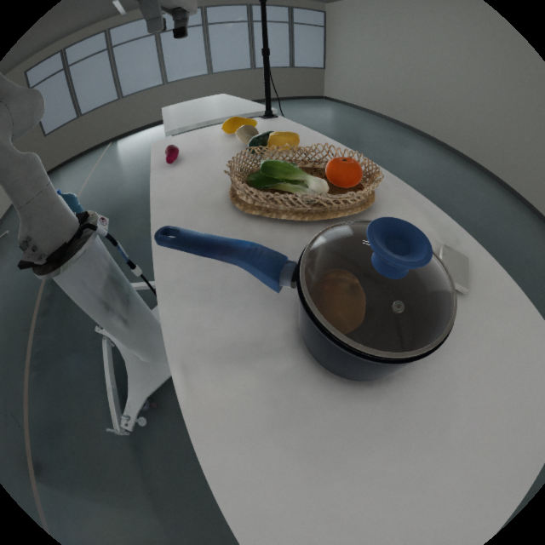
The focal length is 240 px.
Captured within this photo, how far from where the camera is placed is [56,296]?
1240 mm

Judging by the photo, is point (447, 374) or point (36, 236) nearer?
point (447, 374)

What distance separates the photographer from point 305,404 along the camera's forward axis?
0.723 feet

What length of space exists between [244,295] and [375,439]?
0.785 ft

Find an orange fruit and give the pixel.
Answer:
(353, 174)

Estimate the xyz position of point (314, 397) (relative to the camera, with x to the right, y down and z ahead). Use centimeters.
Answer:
(4.5, 13.2, 22.5)

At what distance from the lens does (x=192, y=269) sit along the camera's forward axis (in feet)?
1.139

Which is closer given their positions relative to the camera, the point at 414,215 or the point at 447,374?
the point at 447,374

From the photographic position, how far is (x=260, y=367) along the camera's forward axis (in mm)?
250

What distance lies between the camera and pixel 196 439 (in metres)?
0.196

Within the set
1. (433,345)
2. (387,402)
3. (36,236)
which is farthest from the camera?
(36,236)

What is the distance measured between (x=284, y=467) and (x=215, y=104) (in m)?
1.838

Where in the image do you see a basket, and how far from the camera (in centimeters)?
(254, 197), 39.3 centimeters

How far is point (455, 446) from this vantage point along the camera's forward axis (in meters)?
0.161

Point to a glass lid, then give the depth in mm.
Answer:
(389, 286), 182 mm

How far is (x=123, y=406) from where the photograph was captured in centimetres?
82.7

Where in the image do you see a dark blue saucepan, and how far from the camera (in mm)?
[370,367], 182 mm

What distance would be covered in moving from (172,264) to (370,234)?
0.976ft

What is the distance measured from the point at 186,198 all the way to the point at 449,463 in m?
0.633

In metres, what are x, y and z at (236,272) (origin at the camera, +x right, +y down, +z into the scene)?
(-0.052, -0.001, 0.341)

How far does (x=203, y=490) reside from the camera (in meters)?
0.621
